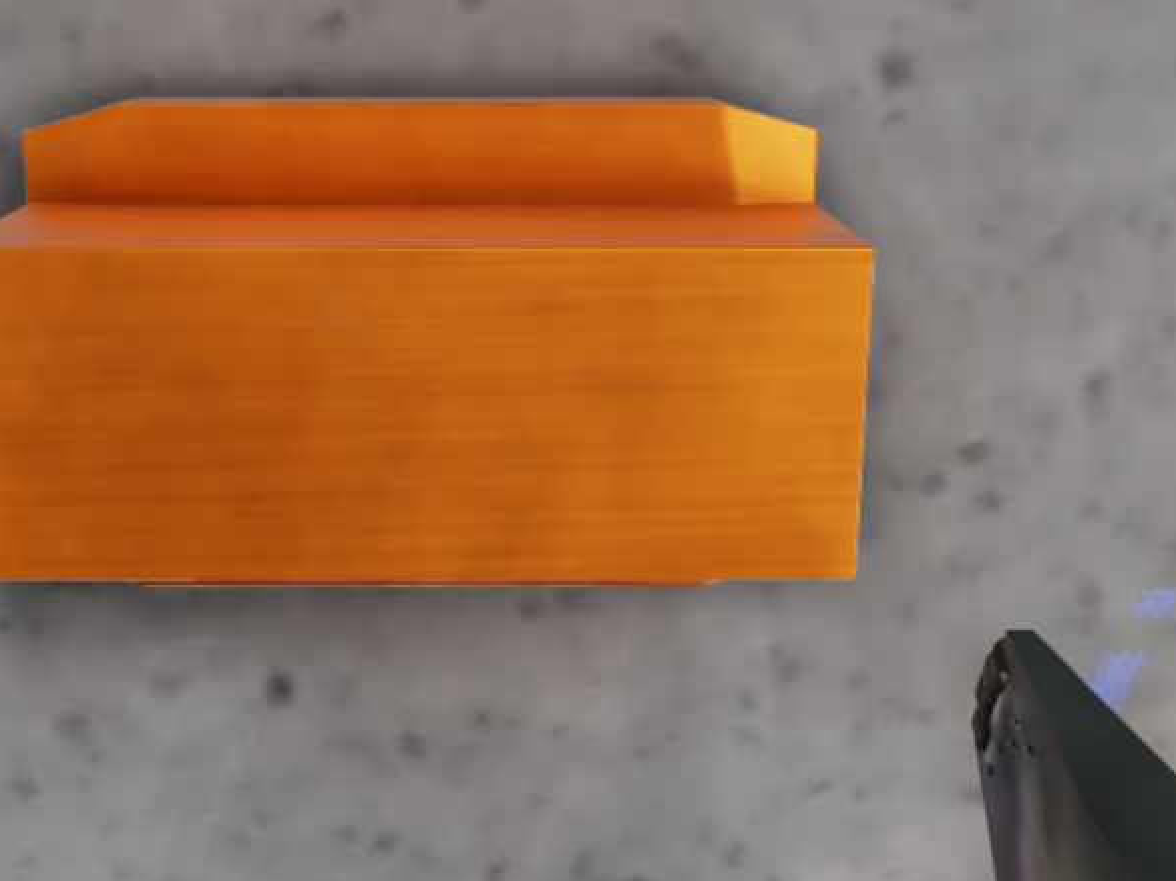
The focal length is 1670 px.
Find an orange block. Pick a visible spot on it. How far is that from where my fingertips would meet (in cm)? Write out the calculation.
Where the fingertips would meet: at (409, 667), depth ≈ 10.5 cm
Orange block: at (524, 410), depth ≈ 11.1 cm
Ahead = object depth - fingertip depth = 11.1 - 10.5 = 0.6 cm
Right of the fingertips ≈ 0.7 cm
Down from the fingertips ≈ -1.6 cm
Total distance = sqrt(ahead^2 + right^2 + down^2) = sqrt(0.6^2 + 0.7^2 + (-1.6)^2) = 1.8 cm
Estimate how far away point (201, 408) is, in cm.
11.1
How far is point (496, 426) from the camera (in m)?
0.111
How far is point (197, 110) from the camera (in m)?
0.124
